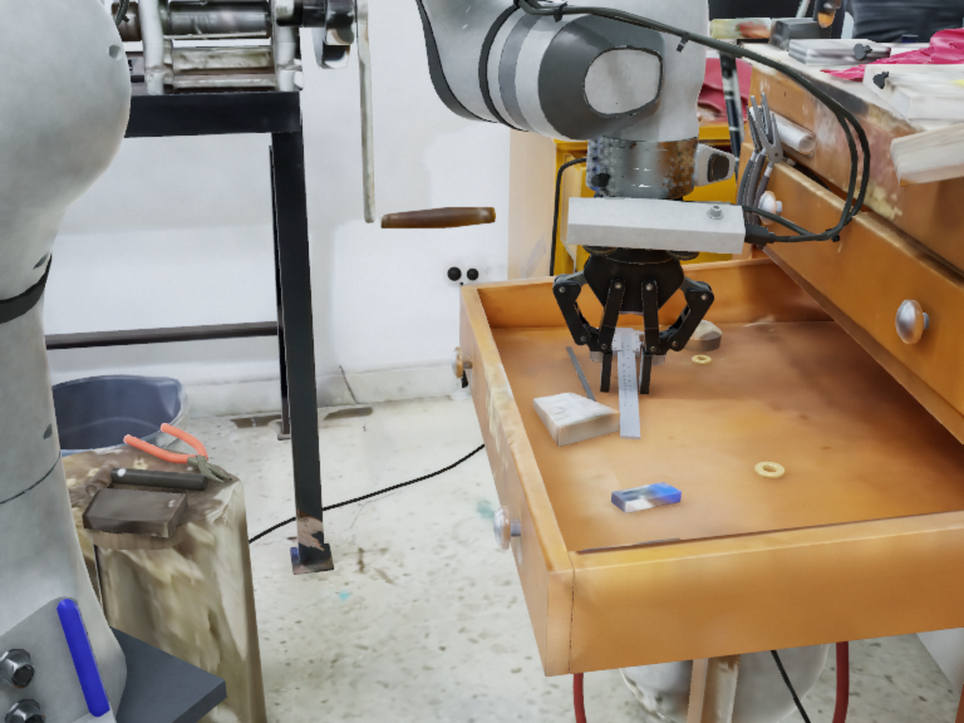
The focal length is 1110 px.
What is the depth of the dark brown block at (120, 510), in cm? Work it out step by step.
Physical size ≈ 11.0 cm
Endpoints: (85, 508), (181, 516)
Size in pixels = sqrt((181 - 85)^2 + (516 - 508)^2) = 96 px
Depth = focal length * physical size / size in pixels = 1110 * 11.0 / 96 = 127.2 cm
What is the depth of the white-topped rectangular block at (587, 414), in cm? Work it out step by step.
Physical size ≈ 5.8 cm
Endpoints: (543, 423), (614, 409)
Size in pixels = sqrt((614 - 543)^2 + (423 - 409)^2) = 72 px
Depth = focal length * physical size / size in pixels = 1110 * 5.8 / 72 = 89.4 cm
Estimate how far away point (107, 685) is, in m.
0.583
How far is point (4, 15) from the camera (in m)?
0.394
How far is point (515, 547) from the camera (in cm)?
76.6
